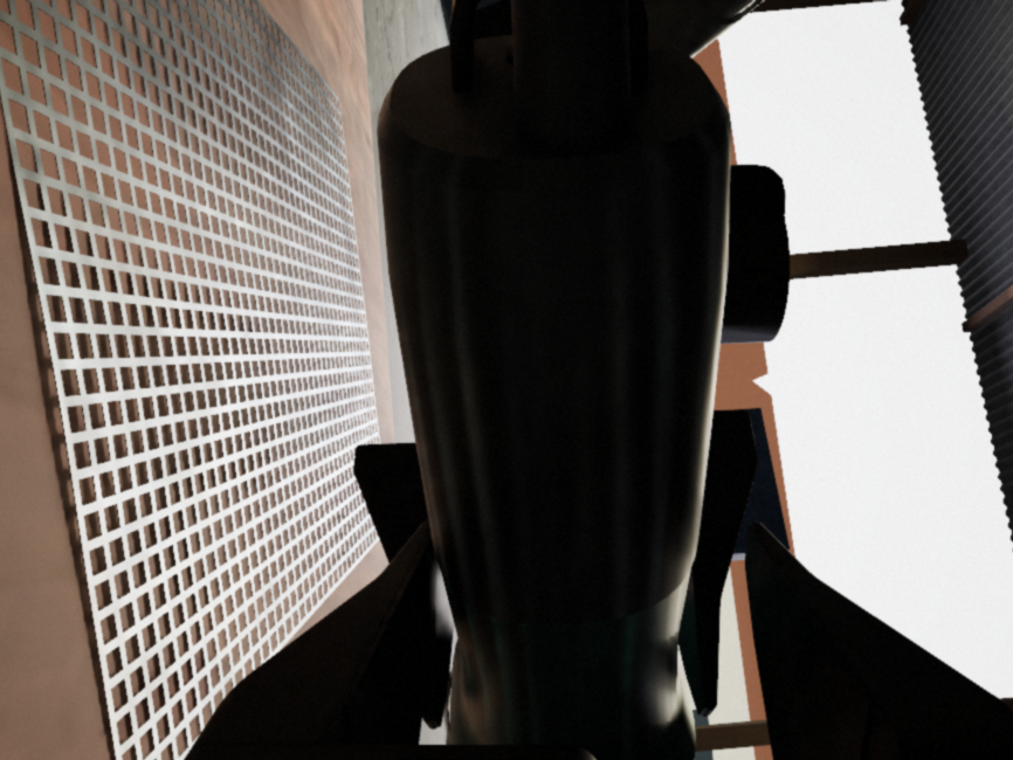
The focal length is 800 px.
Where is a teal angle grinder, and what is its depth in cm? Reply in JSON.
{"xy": [521, 207], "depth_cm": 9.9}
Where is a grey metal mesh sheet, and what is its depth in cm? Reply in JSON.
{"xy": [163, 512], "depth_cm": 35.8}
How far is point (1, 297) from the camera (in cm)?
26.6
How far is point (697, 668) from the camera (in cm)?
20.3
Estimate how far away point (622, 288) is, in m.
0.108
